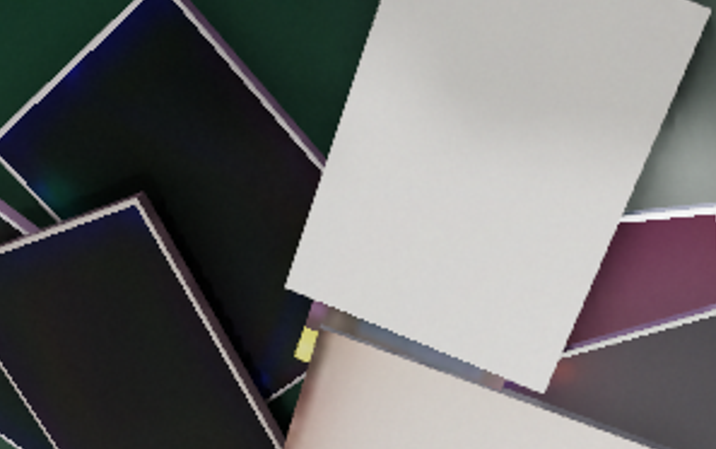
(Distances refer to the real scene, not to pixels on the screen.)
Straight-line distance, the spot at pixel (526, 266) to the spot at pixel (285, 175)? 0.04 m
How far does the camera sit from the white panel located at (425, 162)? 0.17 m
Give me the depth of the spot at pixel (386, 30). 0.16 m
Say which is more distant from the camera: the spot at pixel (283, 394) or the spot at pixel (336, 13). the spot at pixel (283, 394)
